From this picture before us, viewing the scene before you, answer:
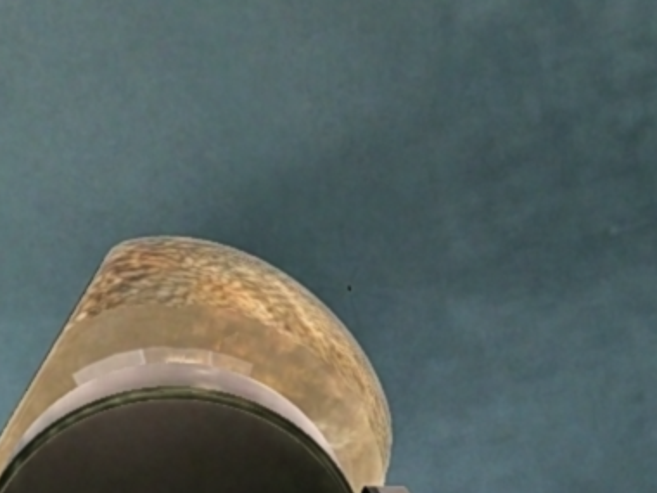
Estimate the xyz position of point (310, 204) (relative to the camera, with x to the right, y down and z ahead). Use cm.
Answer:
(-0.6, -1.2, 26.7)

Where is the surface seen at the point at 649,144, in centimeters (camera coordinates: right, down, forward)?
(9.3, -2.9, 28.1)

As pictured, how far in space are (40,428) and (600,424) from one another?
207mm

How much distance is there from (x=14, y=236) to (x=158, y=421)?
5.67 inches

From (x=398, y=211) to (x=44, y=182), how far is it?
10.6cm

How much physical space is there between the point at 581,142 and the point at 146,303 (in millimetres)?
165

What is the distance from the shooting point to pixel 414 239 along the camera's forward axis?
27.3 centimetres

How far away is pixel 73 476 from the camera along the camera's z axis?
129 millimetres

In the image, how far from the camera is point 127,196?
0.845 feet

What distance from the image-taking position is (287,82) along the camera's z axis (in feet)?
0.86

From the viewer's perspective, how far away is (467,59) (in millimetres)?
269

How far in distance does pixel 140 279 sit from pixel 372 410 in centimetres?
5.2

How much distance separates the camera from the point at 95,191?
25.6 centimetres

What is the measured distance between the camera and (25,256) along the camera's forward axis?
0.835 ft

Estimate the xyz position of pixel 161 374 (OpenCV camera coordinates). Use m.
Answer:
(-0.027, 0.020, 0.138)

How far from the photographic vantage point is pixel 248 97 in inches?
10.24

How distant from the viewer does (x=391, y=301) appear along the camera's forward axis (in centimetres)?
27.4
